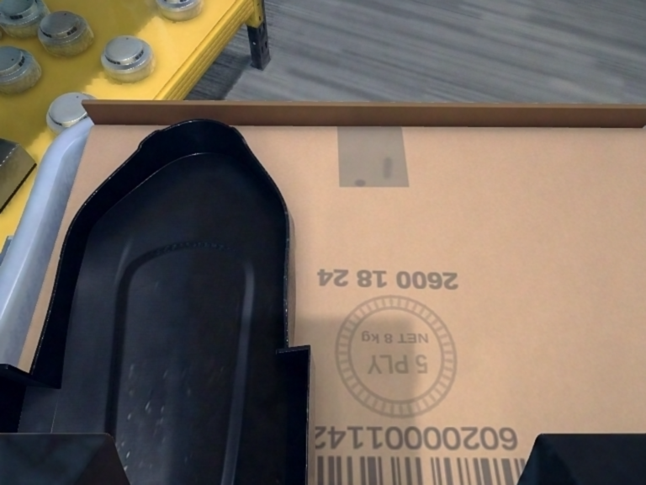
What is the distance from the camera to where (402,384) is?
234 mm

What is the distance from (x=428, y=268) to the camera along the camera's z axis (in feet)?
0.875

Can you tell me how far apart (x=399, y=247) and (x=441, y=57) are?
1.099 metres

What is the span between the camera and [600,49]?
1229 millimetres

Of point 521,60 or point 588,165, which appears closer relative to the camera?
point 588,165

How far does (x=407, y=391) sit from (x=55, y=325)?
18.6cm

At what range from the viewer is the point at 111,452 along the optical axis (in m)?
0.048

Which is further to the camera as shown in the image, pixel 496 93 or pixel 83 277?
pixel 496 93

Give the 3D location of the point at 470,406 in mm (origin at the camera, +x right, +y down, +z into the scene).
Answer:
(79, 88, 230)

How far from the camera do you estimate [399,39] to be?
48.36 inches

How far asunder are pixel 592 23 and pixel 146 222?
1.507m

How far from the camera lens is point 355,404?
22.9 centimetres

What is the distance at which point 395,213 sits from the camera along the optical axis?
0.284 meters

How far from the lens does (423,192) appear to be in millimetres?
293

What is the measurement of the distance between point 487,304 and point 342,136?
153 mm

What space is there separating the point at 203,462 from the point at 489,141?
276 mm

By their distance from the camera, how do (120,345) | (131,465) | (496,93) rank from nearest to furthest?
1. (131,465)
2. (120,345)
3. (496,93)

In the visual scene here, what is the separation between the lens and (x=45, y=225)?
1.153 ft

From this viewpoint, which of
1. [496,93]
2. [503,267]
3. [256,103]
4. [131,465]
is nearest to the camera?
[131,465]

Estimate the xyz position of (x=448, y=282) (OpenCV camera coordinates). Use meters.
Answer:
(0.077, 0.024, 0.263)

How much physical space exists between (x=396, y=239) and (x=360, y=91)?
0.949 metres

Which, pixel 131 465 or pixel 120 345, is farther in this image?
pixel 120 345

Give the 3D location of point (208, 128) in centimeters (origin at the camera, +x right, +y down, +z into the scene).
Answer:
(-7.8, -7.7, 29.0)
